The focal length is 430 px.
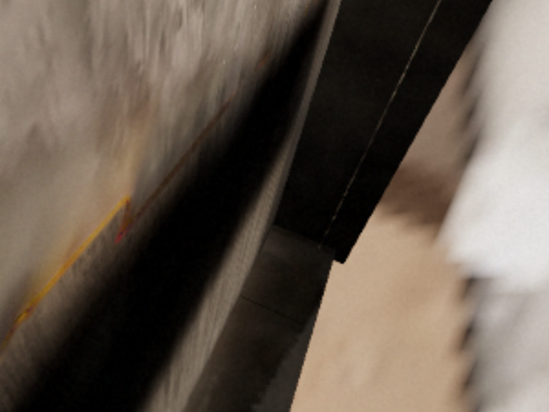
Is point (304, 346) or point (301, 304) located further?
point (301, 304)

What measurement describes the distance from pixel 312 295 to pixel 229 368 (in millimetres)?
321

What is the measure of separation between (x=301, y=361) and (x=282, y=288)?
21.0 centimetres

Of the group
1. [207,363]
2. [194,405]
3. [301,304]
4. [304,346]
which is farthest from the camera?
[301,304]

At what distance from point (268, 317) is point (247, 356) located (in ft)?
0.398

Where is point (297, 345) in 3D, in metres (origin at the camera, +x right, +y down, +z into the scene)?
(0.059, 0.382, 1.166)

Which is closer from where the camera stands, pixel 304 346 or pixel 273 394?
pixel 273 394

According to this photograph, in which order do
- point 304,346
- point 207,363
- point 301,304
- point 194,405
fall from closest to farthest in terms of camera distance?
point 194,405
point 207,363
point 304,346
point 301,304

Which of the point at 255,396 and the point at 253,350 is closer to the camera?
the point at 255,396

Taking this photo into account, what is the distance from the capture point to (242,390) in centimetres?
106.0

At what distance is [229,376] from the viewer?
1.075 metres

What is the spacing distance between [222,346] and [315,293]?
1.041 ft

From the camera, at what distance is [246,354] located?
3.673 feet

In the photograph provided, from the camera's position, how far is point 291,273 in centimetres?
130.7

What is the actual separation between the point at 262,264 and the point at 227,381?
0.353 meters

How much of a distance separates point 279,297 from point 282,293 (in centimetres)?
1.7

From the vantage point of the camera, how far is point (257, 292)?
4.075 feet

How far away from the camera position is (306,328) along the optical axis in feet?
3.945

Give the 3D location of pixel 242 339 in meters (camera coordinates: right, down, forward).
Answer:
(-0.084, 0.363, 1.142)

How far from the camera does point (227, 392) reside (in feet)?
3.444

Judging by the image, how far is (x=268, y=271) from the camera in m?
1.294

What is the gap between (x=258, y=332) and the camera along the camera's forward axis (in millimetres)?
1165

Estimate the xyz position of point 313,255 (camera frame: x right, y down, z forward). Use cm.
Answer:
(12.2, 17.2, 136.9)
